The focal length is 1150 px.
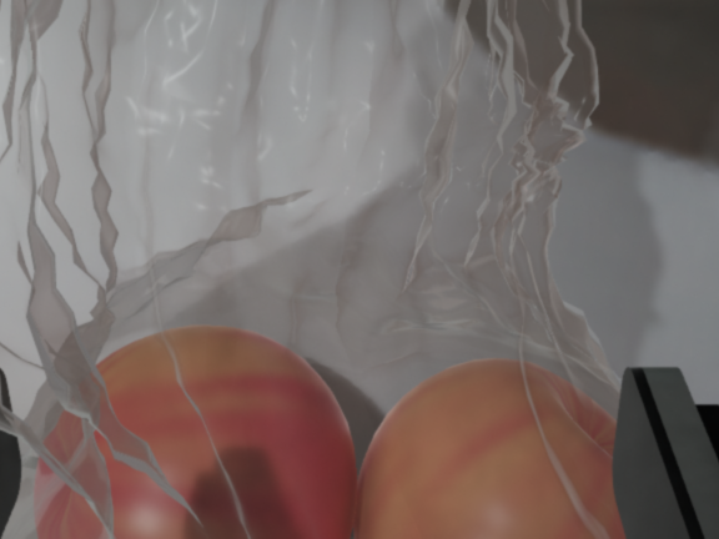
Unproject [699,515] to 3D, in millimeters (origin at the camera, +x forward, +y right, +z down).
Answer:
(128, 38, 27)

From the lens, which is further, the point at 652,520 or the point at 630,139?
the point at 630,139

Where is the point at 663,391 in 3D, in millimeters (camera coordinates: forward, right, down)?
(149, 39, 16)

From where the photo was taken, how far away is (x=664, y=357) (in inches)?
12.16

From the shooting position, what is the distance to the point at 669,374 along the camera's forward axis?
152 millimetres

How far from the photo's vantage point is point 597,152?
298 millimetres

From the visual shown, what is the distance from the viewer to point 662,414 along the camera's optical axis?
14.4cm

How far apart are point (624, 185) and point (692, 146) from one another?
0.065ft

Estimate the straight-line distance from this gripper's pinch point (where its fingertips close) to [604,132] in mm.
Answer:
156

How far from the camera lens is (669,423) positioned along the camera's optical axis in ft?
0.47

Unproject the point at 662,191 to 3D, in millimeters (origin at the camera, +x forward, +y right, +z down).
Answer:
(300, 79, -20)

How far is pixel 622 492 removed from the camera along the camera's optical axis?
0.522ft

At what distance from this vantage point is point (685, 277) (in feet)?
1.00

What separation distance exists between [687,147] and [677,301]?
0.134ft

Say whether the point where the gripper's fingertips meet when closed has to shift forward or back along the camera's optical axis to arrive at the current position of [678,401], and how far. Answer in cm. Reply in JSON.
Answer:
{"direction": "back", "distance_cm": 2.1}

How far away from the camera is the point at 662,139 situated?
29.7cm

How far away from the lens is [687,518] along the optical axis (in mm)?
127

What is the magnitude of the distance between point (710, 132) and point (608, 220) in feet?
0.11

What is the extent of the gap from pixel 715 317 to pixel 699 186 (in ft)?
0.12

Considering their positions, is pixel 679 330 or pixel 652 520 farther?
pixel 679 330

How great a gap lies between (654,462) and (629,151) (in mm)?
170

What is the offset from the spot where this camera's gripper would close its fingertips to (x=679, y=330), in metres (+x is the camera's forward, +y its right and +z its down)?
(0.140, 0.092, -0.002)

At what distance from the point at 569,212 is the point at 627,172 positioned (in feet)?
0.06
